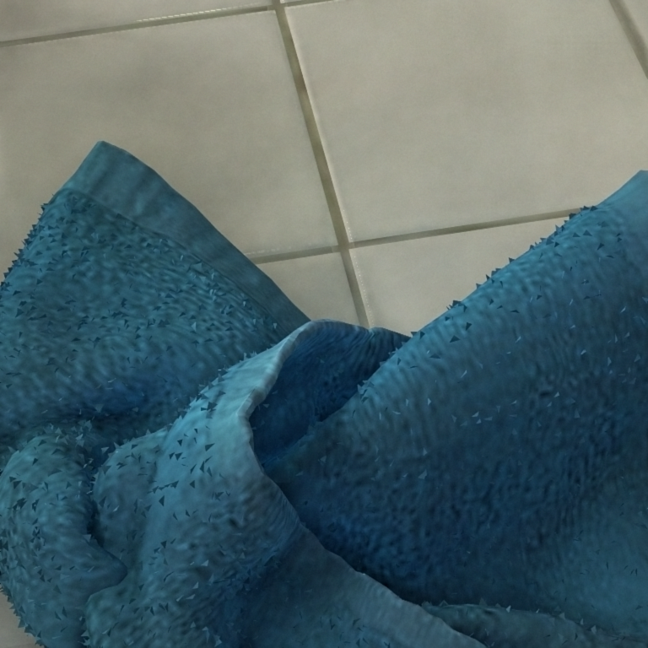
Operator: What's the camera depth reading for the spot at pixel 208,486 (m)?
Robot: roughly 0.342 metres
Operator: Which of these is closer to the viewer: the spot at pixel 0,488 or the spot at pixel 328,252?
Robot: the spot at pixel 0,488
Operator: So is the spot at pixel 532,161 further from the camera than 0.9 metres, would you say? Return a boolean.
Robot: false
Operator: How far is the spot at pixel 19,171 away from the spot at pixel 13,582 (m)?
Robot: roughly 0.182 metres
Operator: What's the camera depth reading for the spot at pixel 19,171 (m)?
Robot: roughly 0.515 metres
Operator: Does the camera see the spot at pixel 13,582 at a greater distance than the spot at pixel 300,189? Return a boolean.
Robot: false
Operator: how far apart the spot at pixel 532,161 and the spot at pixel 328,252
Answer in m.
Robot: roughly 0.068 metres
